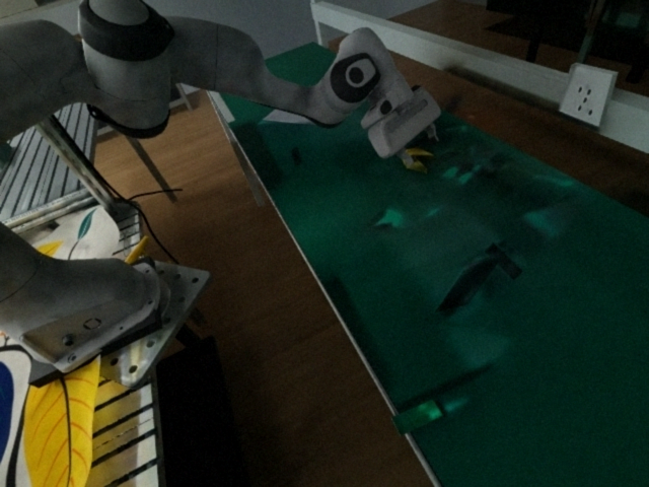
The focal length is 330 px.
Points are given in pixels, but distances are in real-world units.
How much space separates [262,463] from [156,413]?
28.76 inches

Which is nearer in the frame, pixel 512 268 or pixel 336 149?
pixel 512 268

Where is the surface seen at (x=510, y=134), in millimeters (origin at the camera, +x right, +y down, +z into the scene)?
(1117, -655, 1958)

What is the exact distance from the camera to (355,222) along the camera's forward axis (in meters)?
0.692

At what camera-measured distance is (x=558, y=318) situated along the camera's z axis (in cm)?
48.3

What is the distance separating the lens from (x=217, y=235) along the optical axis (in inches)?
72.76

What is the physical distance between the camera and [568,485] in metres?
0.361

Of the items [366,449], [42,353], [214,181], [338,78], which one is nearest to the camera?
[42,353]

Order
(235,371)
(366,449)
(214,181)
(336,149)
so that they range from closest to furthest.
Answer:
(336,149) < (366,449) < (235,371) < (214,181)

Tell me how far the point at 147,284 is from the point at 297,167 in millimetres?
463

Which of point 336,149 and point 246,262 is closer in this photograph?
point 336,149

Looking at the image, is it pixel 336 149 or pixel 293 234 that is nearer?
pixel 293 234

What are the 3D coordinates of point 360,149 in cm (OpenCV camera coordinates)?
(9.6, -25.0, 86.9)

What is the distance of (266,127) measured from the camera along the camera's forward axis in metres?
1.053

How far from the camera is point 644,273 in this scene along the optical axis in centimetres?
50.3

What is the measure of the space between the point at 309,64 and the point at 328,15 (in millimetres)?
208

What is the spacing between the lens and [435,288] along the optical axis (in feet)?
1.814

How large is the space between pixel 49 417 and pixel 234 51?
0.648 m

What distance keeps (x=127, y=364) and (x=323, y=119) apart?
0.615m

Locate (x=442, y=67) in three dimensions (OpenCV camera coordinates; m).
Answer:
(0.320, -0.477, 0.883)

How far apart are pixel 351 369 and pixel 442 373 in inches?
31.52

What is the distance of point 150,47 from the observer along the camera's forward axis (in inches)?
17.44

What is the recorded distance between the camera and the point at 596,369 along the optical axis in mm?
429
